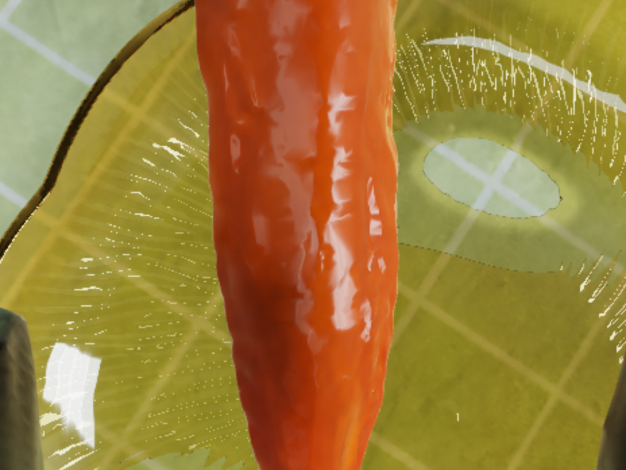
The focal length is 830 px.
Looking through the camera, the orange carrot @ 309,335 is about 11.5 centimetres away.
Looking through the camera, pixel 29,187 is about 22.6 centimetres away.
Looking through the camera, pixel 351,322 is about 11.7 centimetres away.
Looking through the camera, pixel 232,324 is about 12.0 centimetres away.
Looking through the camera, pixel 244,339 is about 12.0 centimetres away.
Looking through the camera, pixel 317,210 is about 11.4 centimetres away.
